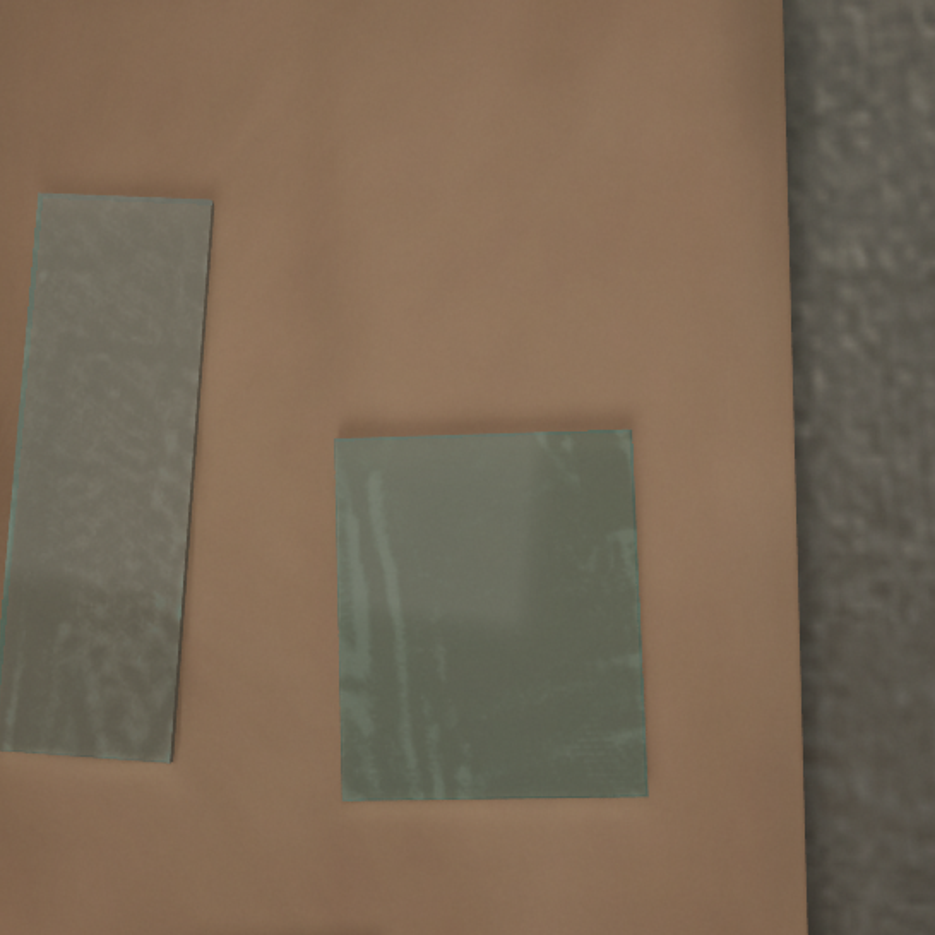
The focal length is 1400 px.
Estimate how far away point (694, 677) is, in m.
0.21
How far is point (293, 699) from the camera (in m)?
0.21
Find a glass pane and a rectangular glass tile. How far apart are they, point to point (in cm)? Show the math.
Glass pane: at (500, 632), depth ≈ 20.6 cm
Rectangular glass tile: at (76, 601), depth ≈ 21.1 cm
Offset in the image plane ≈ 6.3 cm
Depth offset = 21.1 - 20.6 = 0.5 cm
Distance = sqrt(offset in the image plane^2 + depth offset^2) = sqrt(6.3^2 + 0.5^2) = 6.3 cm
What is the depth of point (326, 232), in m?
0.22
